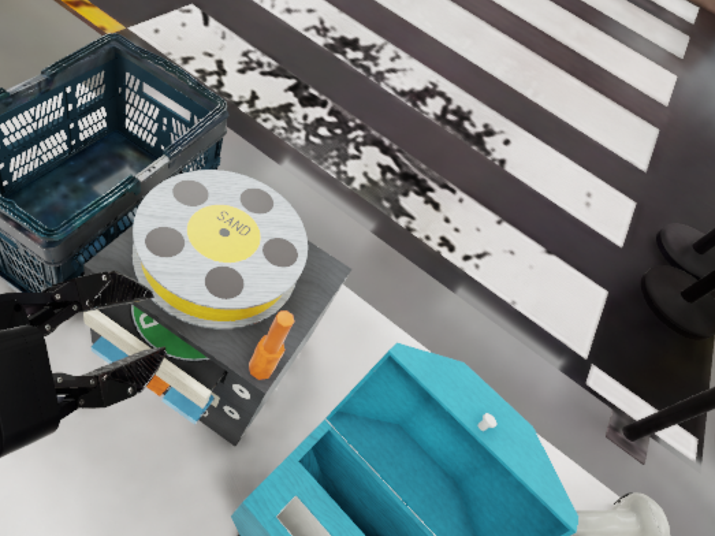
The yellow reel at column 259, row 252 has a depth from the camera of 49.2 centimeters.
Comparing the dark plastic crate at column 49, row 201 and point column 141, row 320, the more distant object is the dark plastic crate at column 49, row 201.
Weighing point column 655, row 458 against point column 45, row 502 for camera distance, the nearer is point column 45, row 502.
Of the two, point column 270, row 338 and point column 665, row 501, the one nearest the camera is point column 270, row 338.
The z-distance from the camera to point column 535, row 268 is 213.3 centimeters.
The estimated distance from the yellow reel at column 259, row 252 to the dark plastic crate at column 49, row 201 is 37.2 centimeters.
